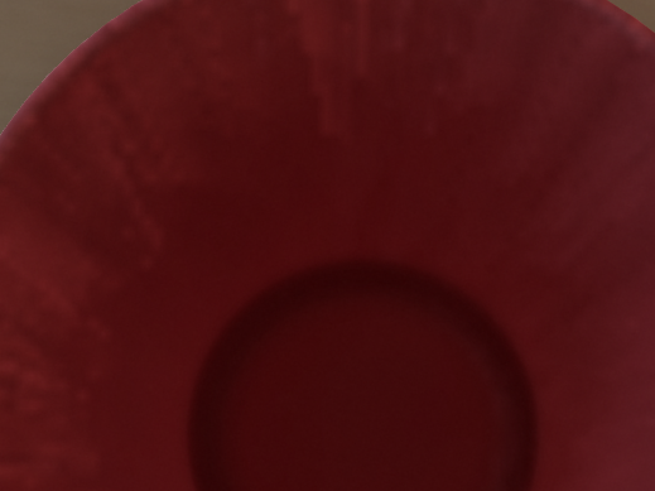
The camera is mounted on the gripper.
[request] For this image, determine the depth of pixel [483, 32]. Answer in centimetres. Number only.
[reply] 11.2
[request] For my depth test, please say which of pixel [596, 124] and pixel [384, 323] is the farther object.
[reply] pixel [384, 323]
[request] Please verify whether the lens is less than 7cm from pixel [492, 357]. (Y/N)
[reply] N.
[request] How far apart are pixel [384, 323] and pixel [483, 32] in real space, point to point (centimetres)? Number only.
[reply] 7.2
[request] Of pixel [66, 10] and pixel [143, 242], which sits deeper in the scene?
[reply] pixel [66, 10]
